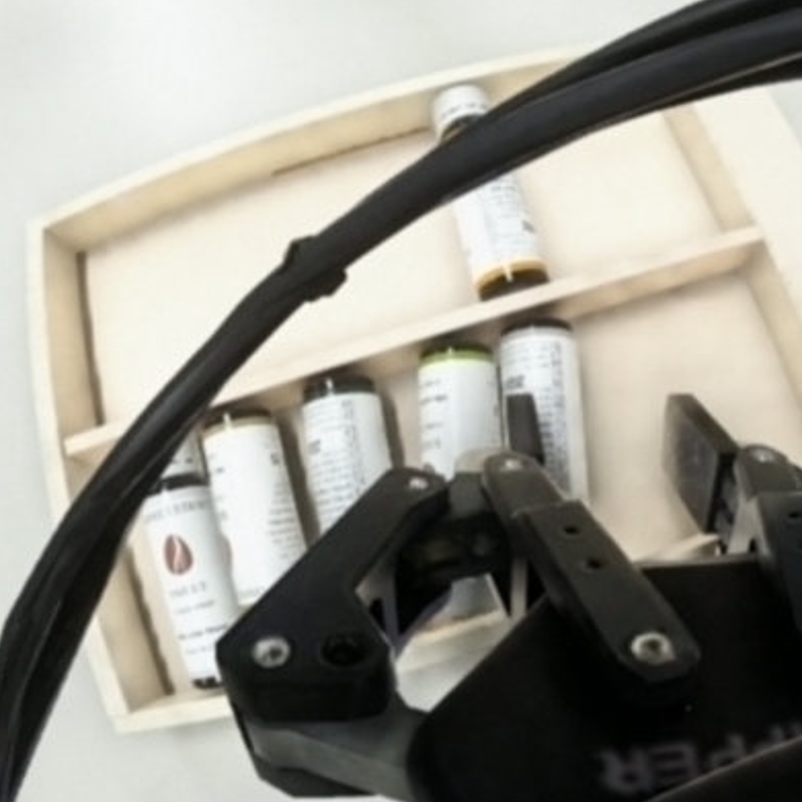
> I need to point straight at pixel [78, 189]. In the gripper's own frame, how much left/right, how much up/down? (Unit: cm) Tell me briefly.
Move the gripper 19.6 centimeters left and 6.7 centimeters up.
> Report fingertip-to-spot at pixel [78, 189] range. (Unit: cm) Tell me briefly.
It measures 22.4 centimeters.
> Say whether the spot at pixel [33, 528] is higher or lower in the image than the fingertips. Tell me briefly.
In the image, the spot at pixel [33, 528] appears lower than the fingertips.
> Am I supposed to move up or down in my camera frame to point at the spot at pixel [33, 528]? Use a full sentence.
It has to go down to point at the spot at pixel [33, 528].
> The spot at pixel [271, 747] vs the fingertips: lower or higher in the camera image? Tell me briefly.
The spot at pixel [271, 747] is lower in the camera image.
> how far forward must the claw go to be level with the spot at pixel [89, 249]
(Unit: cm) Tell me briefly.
6.7 centimeters ahead.
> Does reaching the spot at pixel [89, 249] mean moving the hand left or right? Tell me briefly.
From what I can see, left.
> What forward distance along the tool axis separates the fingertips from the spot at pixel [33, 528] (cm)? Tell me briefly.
It's 0.7 centimeters.
